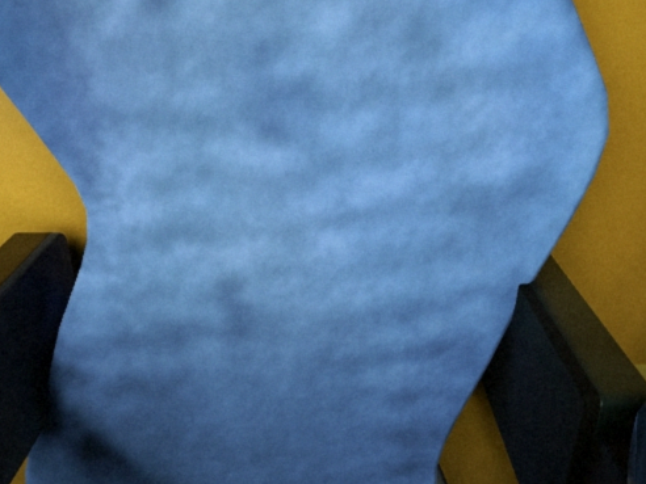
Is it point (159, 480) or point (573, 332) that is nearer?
point (573, 332)

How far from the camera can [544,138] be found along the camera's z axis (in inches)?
2.64

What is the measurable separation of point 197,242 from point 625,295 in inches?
2.68

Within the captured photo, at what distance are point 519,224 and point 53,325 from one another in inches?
2.47

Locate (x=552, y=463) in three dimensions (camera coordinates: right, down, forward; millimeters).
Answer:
(23, 23, 64)

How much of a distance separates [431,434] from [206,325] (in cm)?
3.4

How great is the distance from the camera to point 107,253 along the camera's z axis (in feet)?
0.236

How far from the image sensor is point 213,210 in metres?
0.070

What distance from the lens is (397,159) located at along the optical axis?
0.222 feet

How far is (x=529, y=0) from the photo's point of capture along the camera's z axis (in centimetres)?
6.1

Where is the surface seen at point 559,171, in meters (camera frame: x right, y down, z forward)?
(0.026, -0.008, 0.069)

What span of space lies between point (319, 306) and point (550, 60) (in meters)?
0.037

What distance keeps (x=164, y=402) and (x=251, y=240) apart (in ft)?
0.087

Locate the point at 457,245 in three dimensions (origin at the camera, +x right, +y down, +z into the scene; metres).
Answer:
(0.016, 0.000, 0.072)

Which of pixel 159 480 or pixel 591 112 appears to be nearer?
pixel 591 112

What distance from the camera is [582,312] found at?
6.9cm

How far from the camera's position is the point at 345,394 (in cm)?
8.1

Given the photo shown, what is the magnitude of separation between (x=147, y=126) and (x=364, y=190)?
2.4 centimetres

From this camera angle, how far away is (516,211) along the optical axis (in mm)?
71

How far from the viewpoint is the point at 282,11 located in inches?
2.40
